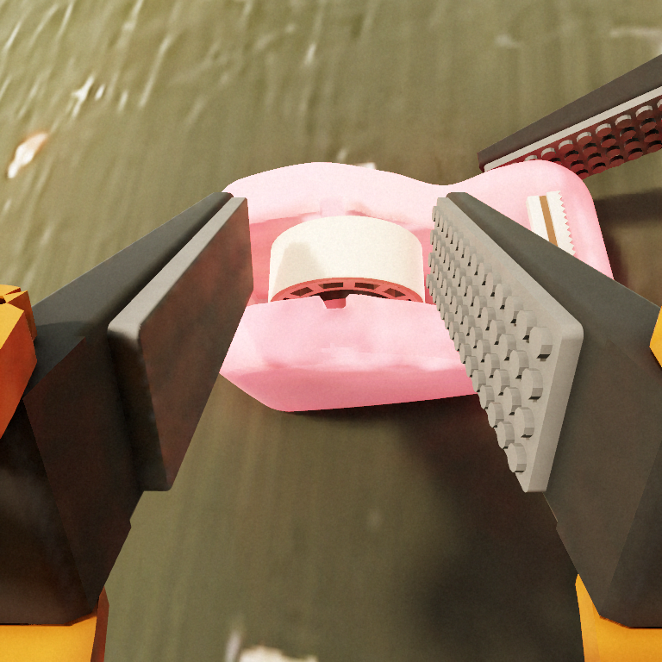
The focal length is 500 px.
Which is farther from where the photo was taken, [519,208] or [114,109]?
[114,109]

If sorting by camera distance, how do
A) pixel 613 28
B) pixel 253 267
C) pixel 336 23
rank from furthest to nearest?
pixel 336 23 > pixel 613 28 > pixel 253 267

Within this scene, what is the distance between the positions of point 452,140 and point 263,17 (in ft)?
0.340

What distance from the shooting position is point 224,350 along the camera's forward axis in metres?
0.081

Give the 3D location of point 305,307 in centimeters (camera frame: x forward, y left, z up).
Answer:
(10.7, 0.5, 0.5)

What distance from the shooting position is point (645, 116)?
109 millimetres

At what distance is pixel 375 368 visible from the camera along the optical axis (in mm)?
109

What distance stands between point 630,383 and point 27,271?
20.9 centimetres

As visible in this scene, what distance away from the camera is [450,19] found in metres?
0.185

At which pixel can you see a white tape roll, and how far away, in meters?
[335, 257], 0.111 meters

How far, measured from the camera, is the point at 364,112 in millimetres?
180

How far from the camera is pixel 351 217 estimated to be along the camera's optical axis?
11.4cm

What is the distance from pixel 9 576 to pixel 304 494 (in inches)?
4.23

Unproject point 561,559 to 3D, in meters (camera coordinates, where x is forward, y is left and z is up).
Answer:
(0.123, -0.057, -0.057)

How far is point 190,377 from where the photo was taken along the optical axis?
0.202 feet

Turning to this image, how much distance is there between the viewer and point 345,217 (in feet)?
0.373

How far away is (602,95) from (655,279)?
56 mm

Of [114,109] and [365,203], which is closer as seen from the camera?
[365,203]
